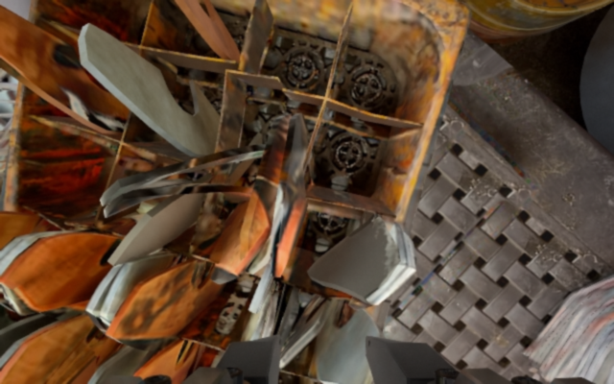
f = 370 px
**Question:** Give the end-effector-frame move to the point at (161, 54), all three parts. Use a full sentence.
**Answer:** The TCP reaches the point at (161, 54) after a tool-frame translation of 11 centimeters to the left, 17 centimeters up and 11 centimeters forward.

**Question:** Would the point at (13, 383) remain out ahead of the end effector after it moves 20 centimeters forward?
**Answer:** No.

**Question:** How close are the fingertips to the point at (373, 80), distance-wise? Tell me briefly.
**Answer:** Distance from the fingertips to the point at (373, 80): 28 centimeters.

